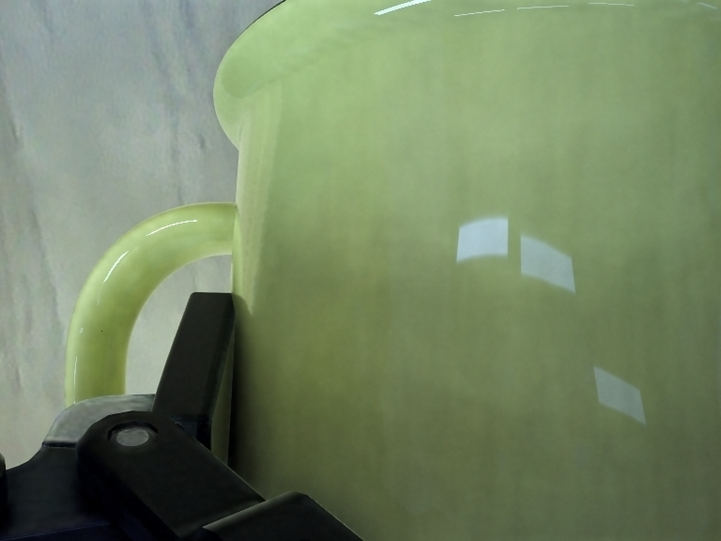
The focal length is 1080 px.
How much depth separates the point at (345, 241) from the point at (21, 412), in centimetres? A rough figure will do. Leave out the unit. 19
How much depth separates the point at (174, 473) from the point at (302, 216), in centimetres? A rough figure will do. Leave out the unit. 3
Work out how far the point at (577, 283) is from the camera's viewpoint. Report lengths in centimetres. A rough figure will do. Leave out the unit. 12
How far back from the lens is the point at (403, 540), in centimetres? A rough figure will do. Leave out the unit. 12
How far is the point at (403, 540) to the point at (577, 283), in centimetres? A rough figure will do. Leave out the unit. 3
